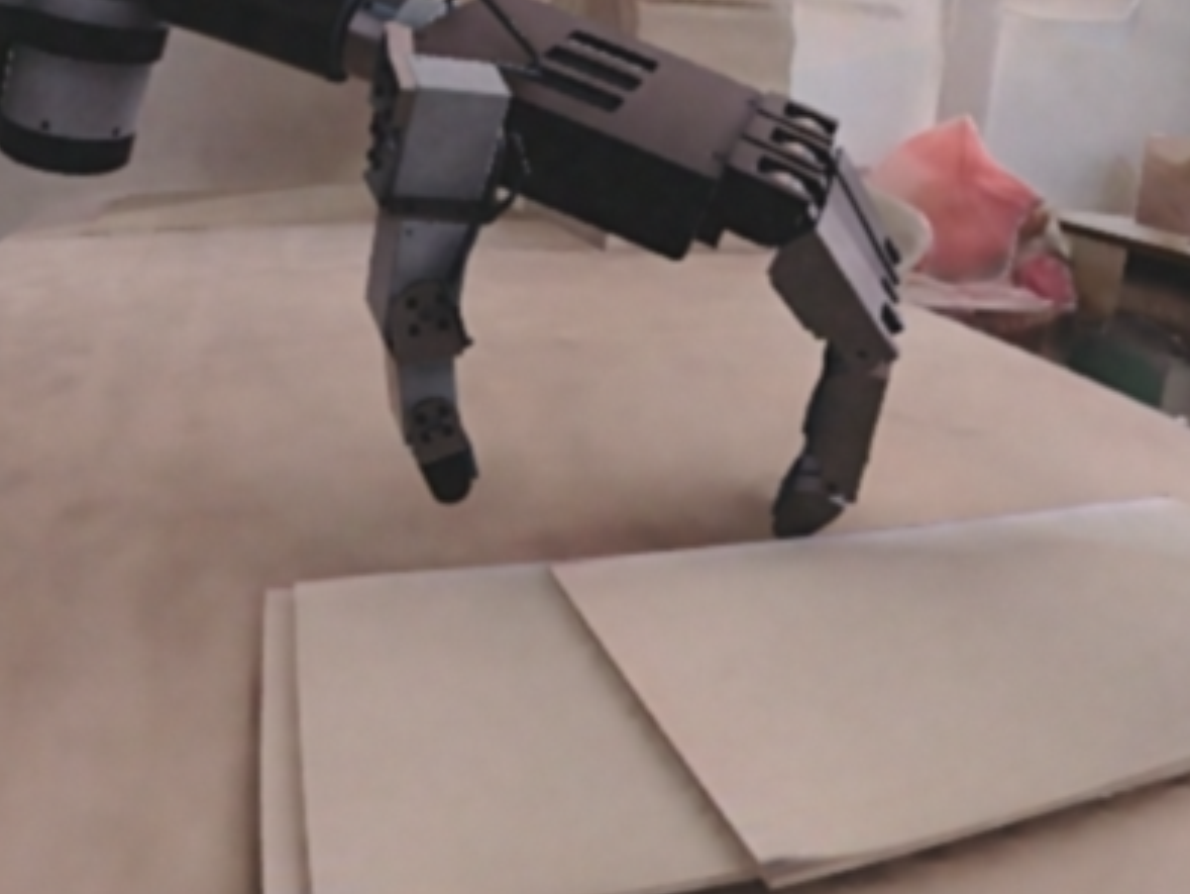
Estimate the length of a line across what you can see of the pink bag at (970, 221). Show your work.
Physical span ~ 30.8 cm
Endpoints: (899, 144), (1011, 265)
Span in the image = sqrt((1011 - 899)**2 + (265 - 144)**2) = 165 px
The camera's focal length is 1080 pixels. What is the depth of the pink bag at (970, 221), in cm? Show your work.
Depth = focal length * physical span / span in the image = 1080 * 30.8 / 165 = 201.6 cm
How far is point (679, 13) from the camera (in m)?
1.010
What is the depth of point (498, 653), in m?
0.323
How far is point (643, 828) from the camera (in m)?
0.250
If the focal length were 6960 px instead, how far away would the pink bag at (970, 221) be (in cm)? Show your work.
Depth = focal length * physical span / span in the image = 6960 * 30.8 / 165 = 1299.2 cm
